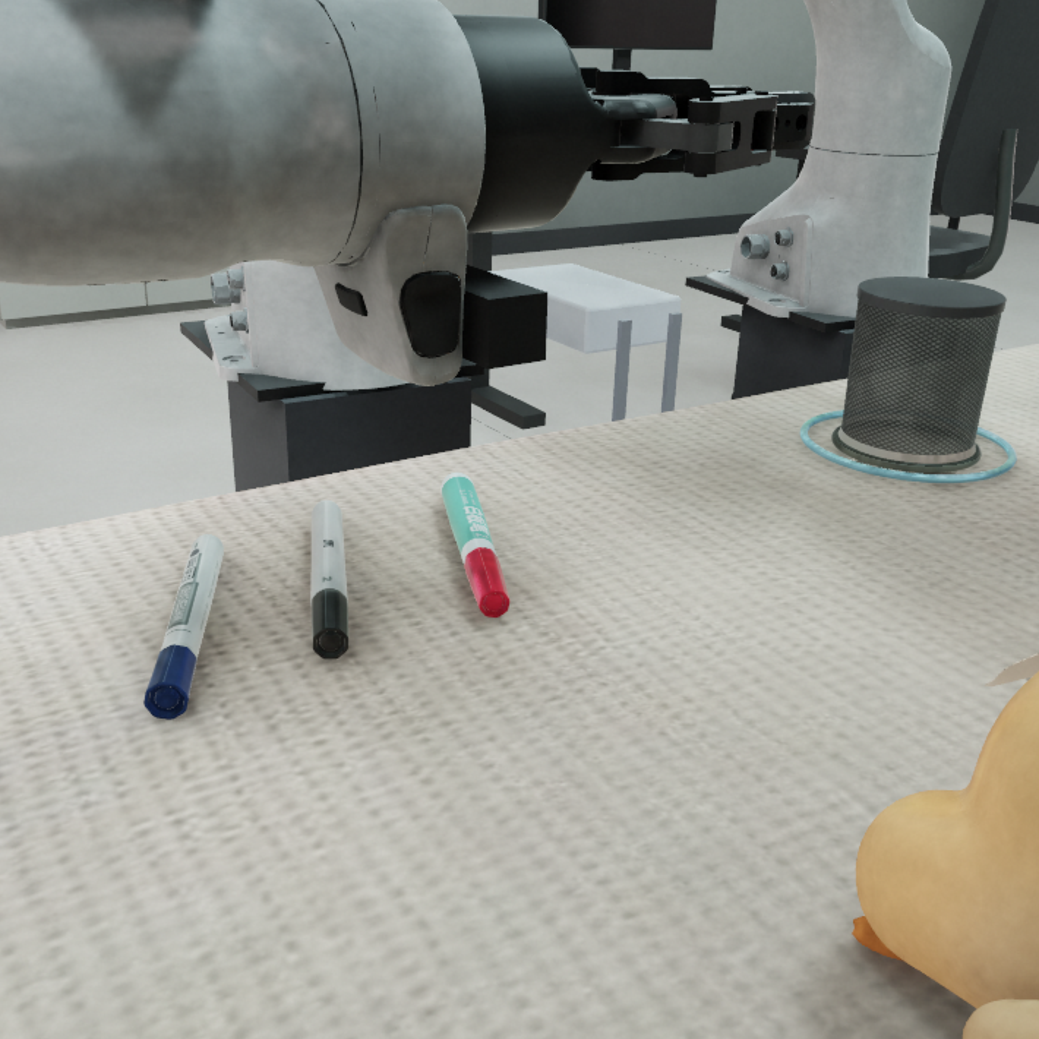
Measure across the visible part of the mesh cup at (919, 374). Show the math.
True size ~ 7.9 cm
Endpoints: (850, 363), (986, 385)
Apparent size = sqrt((986 - 850)**2 + (385 - 363)**2) = 138 px
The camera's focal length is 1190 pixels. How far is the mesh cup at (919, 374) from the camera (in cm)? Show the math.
Distance = focal length * true size / apparent size = 1190 * 7.9 / 138 = 68.1 cm
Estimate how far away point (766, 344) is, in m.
1.118
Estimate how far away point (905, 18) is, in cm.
95.9
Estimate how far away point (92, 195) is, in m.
0.334
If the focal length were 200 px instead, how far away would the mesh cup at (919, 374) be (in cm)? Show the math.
Distance = focal length * true size / apparent size = 200 * 7.9 / 138 = 11.4 cm
